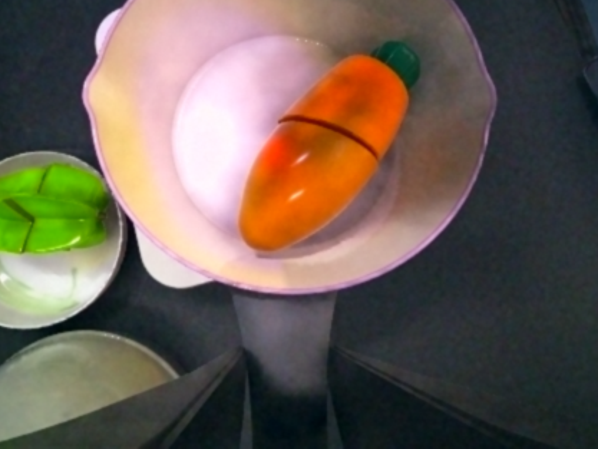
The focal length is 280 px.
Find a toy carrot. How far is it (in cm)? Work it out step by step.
Pixel: (321, 171)
Opposite edges: (251, 248), (338, 132)
Apparent size = sqrt((338 - 251)^2 + (248 - 132)^2) = 145 px
Physical size: about 4.3 cm
Distance = focal length * physical size / apparent size = 280 * 4.3 / 145 = 8.3 cm
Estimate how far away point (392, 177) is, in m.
0.109
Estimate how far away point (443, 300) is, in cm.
17.1
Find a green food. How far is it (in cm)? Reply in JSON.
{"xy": [65, 211], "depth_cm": 13.9}
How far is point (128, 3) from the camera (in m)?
0.087
